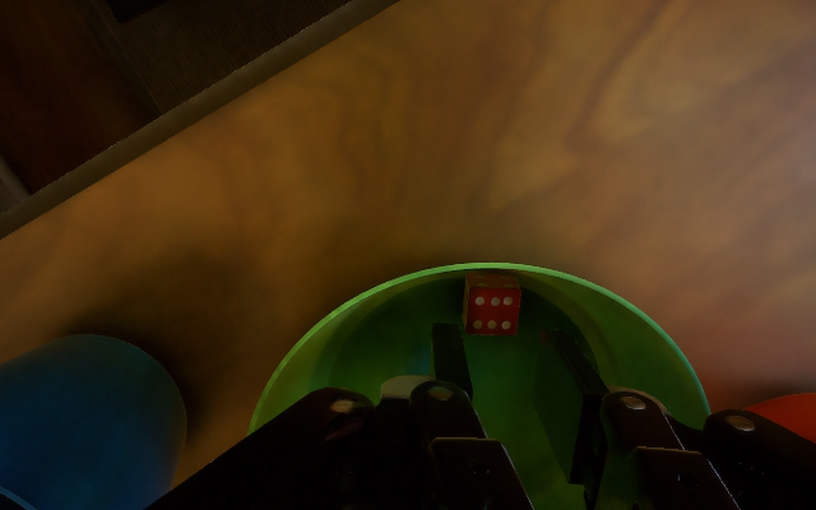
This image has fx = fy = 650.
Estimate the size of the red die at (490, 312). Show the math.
Actual span ≈ 1.9 cm
Edge pixels: (488, 335), (494, 274)
Span in the image = √((494 − 488)² + (335 − 274)²) = 61 px
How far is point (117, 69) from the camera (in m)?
0.908
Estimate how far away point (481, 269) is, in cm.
19.2
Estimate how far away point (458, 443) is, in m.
0.100
